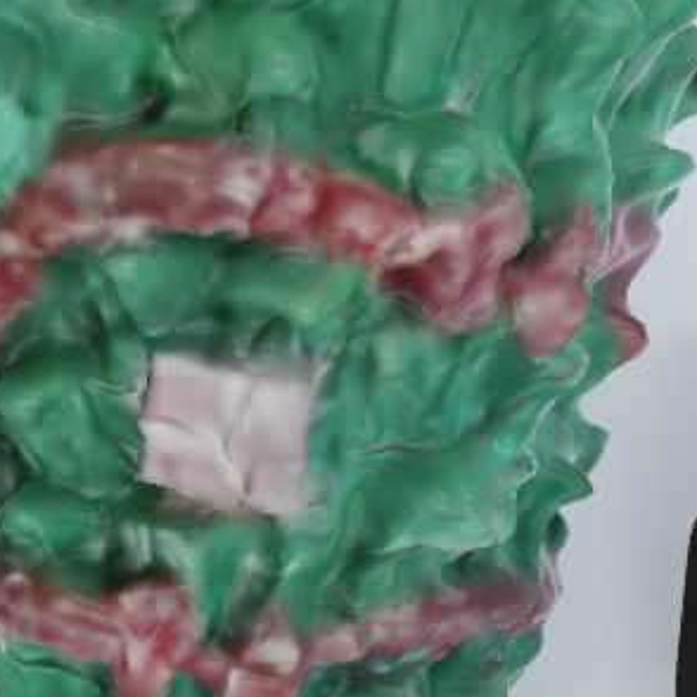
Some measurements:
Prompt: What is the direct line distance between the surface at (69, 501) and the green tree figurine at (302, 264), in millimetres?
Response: 33 mm

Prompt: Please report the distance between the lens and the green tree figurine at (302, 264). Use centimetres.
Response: I'd estimate 14.6 cm.

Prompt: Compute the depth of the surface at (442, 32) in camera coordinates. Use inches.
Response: 5.8 in or so.

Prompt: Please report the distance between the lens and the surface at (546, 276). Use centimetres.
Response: 15.7 cm.

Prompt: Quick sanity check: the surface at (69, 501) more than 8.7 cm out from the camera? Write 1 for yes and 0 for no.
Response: 1

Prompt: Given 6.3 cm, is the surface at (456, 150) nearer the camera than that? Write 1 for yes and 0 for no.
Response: 0

